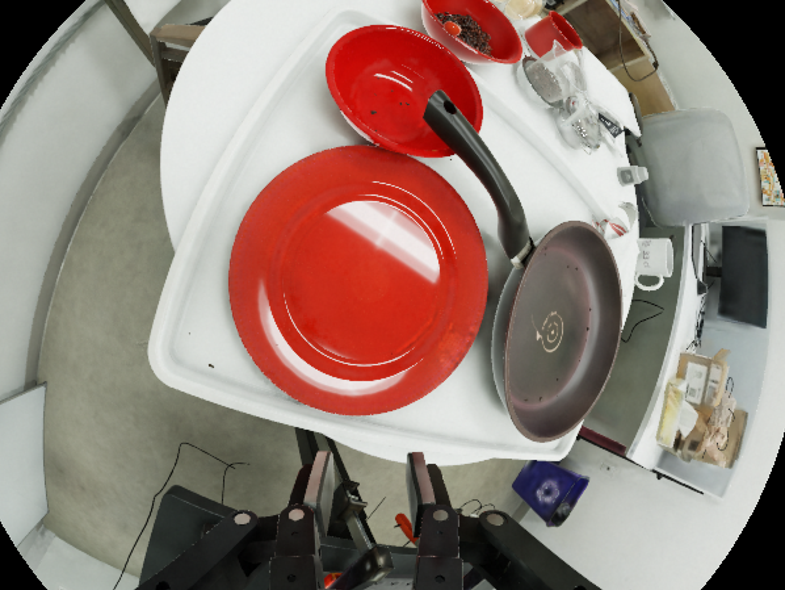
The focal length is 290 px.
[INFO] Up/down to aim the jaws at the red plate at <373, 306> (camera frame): Up
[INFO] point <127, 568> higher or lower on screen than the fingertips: Lower
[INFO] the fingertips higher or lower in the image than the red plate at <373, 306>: Lower
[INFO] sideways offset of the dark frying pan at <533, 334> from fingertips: Right by 223 mm
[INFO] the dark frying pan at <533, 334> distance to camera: 366 mm
